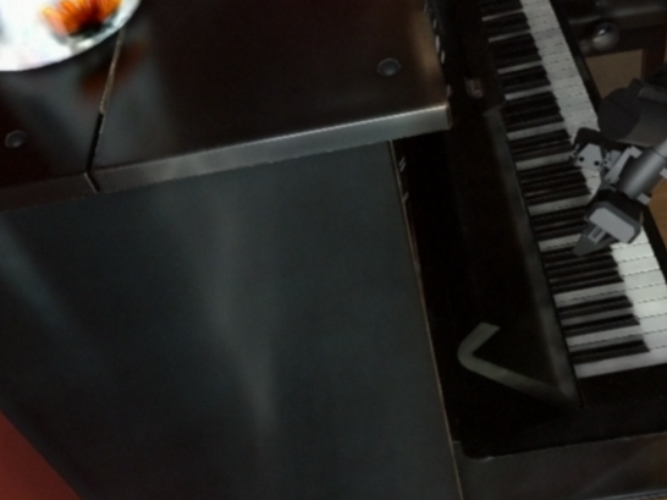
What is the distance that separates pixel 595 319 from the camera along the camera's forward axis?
3.398ft

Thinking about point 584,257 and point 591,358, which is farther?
point 584,257

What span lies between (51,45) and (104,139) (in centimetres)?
11.2

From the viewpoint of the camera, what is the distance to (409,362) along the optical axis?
68.6 centimetres

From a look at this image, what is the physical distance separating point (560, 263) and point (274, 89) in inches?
26.89

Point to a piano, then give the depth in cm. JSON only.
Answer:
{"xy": [251, 56], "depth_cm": 55.8}

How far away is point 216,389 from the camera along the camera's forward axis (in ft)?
2.304

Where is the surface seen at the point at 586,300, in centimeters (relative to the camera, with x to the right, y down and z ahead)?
(32.2, 6.4, 105.9)

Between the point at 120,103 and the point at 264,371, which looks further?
the point at 264,371

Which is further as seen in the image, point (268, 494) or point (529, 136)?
point (529, 136)

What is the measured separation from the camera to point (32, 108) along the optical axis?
1.870 feet

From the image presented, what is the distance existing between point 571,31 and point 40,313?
45.10 inches

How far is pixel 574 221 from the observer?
3.775 feet

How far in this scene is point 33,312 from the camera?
0.622 m

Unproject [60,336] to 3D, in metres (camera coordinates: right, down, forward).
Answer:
(-0.207, 0.066, 0.643)

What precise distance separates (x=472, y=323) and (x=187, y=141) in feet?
1.256

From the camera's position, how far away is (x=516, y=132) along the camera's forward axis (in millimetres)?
1301

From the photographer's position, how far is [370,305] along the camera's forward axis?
631mm
